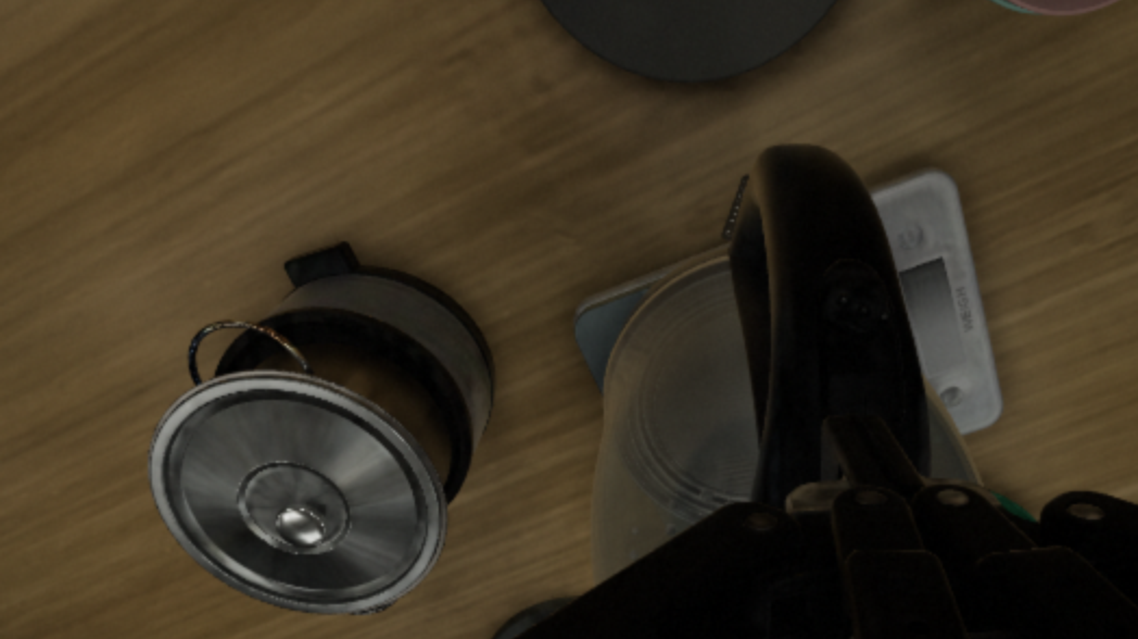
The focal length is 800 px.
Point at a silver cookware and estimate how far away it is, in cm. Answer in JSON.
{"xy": [346, 492], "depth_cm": 32.8}
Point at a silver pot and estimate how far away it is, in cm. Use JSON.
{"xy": [415, 407], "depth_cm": 35.4}
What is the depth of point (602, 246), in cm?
41.2
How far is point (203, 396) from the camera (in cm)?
31.0
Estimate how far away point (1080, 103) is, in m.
0.377
